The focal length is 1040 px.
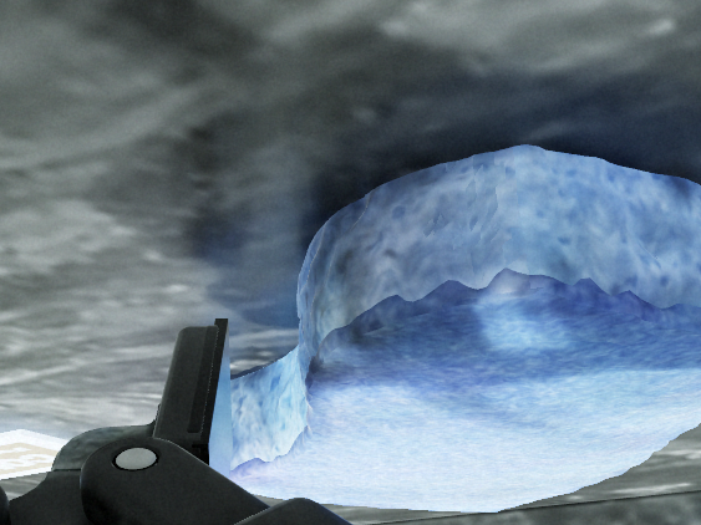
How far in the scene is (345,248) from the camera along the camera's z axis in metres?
0.13

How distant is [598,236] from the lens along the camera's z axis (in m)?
0.12

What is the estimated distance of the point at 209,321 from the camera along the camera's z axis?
170mm

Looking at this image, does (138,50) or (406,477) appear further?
(406,477)

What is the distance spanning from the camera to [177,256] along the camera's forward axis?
0.14 m

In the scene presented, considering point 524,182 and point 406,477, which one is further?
point 406,477

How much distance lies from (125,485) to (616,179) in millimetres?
64

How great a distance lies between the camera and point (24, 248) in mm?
141

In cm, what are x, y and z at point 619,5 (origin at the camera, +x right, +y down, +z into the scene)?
(2.4, -2.3, 9.4)

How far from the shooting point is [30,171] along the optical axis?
0.12 metres

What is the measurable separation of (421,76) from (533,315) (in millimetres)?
30

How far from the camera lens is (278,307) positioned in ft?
0.54

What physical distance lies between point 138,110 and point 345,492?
4.19 inches

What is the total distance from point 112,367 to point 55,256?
53 mm

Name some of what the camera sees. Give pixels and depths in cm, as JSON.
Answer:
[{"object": "blue sponge", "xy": [536, 299], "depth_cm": 11.2}]

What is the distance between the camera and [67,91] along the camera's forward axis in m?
0.10

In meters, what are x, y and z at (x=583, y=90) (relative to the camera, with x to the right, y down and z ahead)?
(0.024, -0.018, 0.107)

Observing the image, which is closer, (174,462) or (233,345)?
(174,462)
